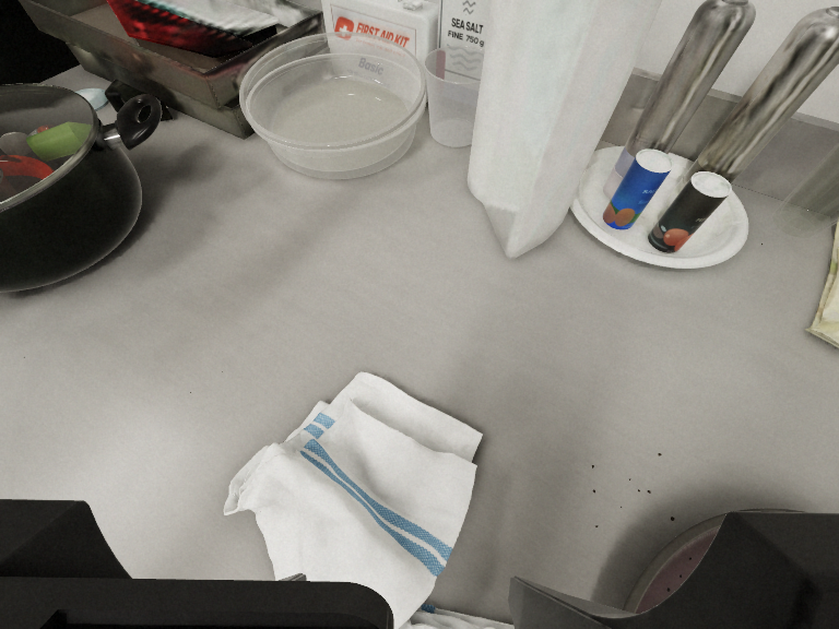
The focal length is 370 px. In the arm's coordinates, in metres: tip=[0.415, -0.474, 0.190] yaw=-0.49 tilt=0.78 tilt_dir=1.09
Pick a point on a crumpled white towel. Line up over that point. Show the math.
Crumpled white towel: at (347, 490)
Spot straight below the gripper: (411, 565)
Error right in the image ≈ -0.047 m
Error up in the image ≈ 0.043 m
Image right, in the arm's axes = (cos(yaw), sin(yaw)) = (cos(-0.49), sin(-0.49)) = (0.882, -0.471)
Image up, in the arm's axes = (-sin(yaw), cos(yaw)) = (0.471, 0.882)
Move = error right × image right + error up × image up = -0.047 × (0.882, -0.471) + 0.043 × (0.471, 0.882) = (-0.021, 0.060) m
New position = tip + move = (0.415, -0.474) + (-0.021, 0.060) = (0.394, -0.414) m
Distance to move = √((-0.021)² + 0.060²) = 0.064 m
Already lined up (within 0.02 m)? 0.064 ≥ 0.02, so no
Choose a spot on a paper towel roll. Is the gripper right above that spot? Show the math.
Paper towel roll: at (539, 150)
Spot straight below the gripper: (411, 565)
Error right in the image ≈ 0.108 m
Error up in the image ≈ 0.315 m
Image right, in the arm's axes = (cos(yaw), sin(yaw)) = (cos(-0.49), sin(-0.49)) = (0.882, -0.471)
Image up, in the arm's axes = (-sin(yaw), cos(yaw)) = (0.471, 0.882)
Move = error right × image right + error up × image up = 0.108 × (0.882, -0.471) + 0.315 × (0.471, 0.882) = (0.244, 0.227) m
New position = tip + move = (0.415, -0.474) + (0.244, 0.227) = (0.659, -0.247) m
Distance to move = √(0.244² + 0.227²) = 0.333 m
Lined up (within 0.02 m)? 0.333 ≥ 0.02, so no
